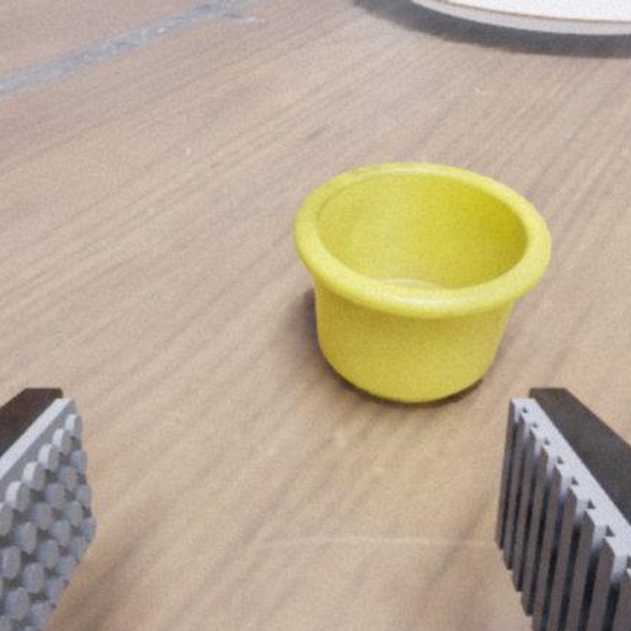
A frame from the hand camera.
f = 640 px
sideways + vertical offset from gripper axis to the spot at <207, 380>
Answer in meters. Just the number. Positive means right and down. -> [-0.024, 0.015]
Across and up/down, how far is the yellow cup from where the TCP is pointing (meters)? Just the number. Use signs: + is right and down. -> [0.023, -0.013]
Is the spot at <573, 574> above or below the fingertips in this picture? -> Below
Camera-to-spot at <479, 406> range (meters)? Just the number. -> 0.149
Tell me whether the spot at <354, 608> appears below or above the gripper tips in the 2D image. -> Below
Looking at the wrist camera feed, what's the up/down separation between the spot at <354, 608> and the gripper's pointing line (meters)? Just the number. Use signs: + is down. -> 0.038
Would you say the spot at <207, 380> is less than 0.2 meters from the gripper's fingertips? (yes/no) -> Yes
